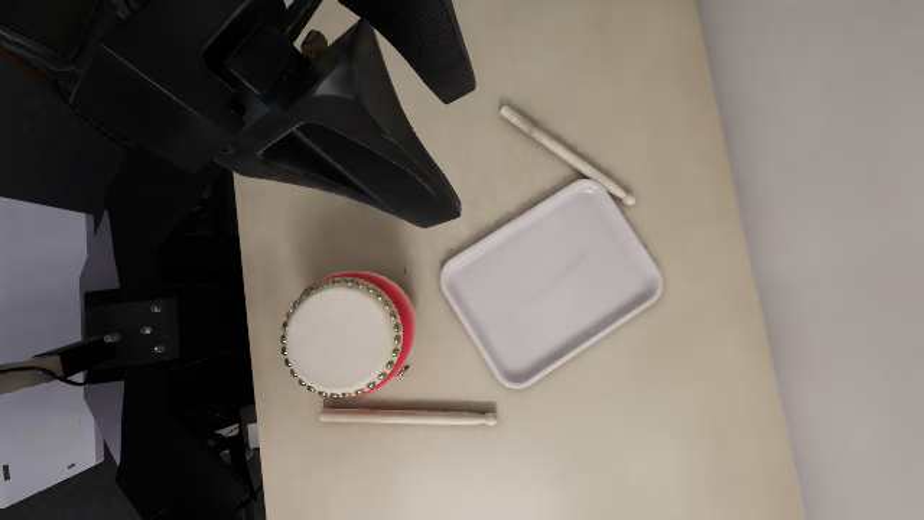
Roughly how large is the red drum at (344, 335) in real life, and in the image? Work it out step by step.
True size ≈ 13.3 cm
Edges: (281, 335), (415, 335)
Size in pixels = 415 − 281 = 134 px
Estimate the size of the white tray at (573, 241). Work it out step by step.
True size ≈ 26.4 cm
Edges: (470, 335), (632, 228)
Size in pixels = √((632 − 470)² + (335 − 228)²) = 194 px
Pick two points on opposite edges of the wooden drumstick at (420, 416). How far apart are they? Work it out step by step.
True size ≈ 22.6 cm
Edges: (320, 414), (498, 419)
Size in pixels = √((498 − 320)² + (419 − 414)²) = 178 px
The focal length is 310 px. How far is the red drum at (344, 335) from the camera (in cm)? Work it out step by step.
Depth = focal length × true size ÷ size in pixels = 310 × 13.3 ÷ 134 = 30.8 cm
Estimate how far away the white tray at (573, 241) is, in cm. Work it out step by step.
Depth = focal length × true size ÷ size in pixels = 310 × 26.4 ÷ 194 = 42.2 cm
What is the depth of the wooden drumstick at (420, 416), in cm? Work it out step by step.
Depth = focal length × true size ÷ size in pixels = 310 × 22.6 ÷ 178 = 39.4 cm
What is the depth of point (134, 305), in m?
0.378
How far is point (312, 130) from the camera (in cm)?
9.1
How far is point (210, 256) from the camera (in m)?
0.516
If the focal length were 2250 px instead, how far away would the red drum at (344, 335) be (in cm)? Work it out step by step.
Depth = focal length × true size ÷ size in pixels = 2250 × 13.3 ÷ 134 = 223.3 cm
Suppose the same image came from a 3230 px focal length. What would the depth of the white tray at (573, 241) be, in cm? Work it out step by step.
Depth = focal length × true size ÷ size in pixels = 3230 × 26.4 ÷ 194 = 439.5 cm
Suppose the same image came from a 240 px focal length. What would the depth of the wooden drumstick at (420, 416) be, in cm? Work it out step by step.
Depth = focal length × true size ÷ size in pixels = 240 × 22.6 ÷ 178 = 30.5 cm
